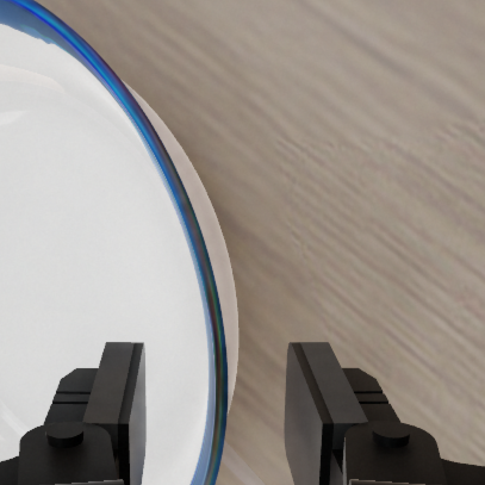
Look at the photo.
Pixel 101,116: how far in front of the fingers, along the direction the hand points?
57 millimeters
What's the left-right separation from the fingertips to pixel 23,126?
left: 44 millimeters
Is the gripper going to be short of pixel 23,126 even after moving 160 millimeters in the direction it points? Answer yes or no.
no
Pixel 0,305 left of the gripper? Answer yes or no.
yes
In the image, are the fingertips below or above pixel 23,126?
below
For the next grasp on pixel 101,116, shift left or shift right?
left
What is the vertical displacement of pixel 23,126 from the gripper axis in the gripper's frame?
up: 39 millimeters
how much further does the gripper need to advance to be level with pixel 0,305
85 millimeters
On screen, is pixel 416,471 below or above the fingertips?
below
